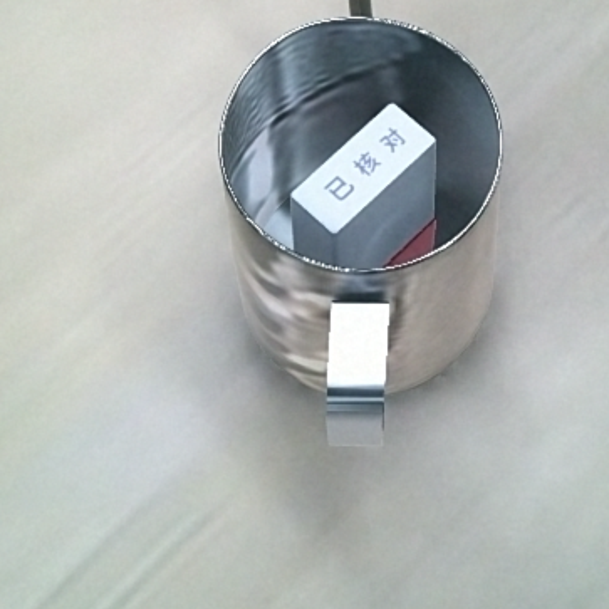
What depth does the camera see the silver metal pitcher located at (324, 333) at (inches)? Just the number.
12.3
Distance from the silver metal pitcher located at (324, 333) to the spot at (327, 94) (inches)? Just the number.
2.5
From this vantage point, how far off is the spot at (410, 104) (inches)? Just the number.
13.2
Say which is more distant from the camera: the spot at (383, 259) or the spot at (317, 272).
spot at (383, 259)
